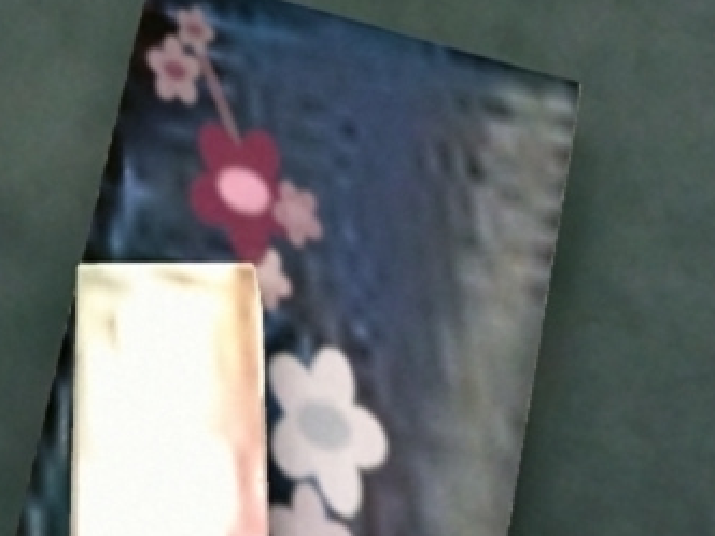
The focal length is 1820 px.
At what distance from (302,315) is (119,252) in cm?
2.2

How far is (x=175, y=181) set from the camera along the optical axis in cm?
21.3

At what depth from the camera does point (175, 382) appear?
0.638 feet

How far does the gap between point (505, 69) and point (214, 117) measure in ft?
0.12

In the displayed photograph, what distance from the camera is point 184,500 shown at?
0.620ft

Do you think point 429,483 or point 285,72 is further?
point 285,72

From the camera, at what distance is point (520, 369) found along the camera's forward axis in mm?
207

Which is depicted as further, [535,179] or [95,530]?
[535,179]

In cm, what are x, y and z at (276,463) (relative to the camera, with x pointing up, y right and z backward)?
(-2.1, -0.9, -19.9)

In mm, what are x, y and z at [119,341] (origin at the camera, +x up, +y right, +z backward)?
(-8, -26, -196)

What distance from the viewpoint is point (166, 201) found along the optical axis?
211 mm

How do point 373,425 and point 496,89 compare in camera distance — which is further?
point 496,89

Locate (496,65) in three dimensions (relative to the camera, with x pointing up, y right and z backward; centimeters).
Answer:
(2.5, 1.7, -22.4)

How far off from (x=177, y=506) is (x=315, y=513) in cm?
1.7

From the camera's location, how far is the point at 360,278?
0.688 feet

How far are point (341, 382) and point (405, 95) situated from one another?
38 mm

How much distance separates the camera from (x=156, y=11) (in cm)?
22.3

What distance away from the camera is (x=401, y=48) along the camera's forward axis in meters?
0.22

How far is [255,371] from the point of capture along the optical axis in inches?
7.72
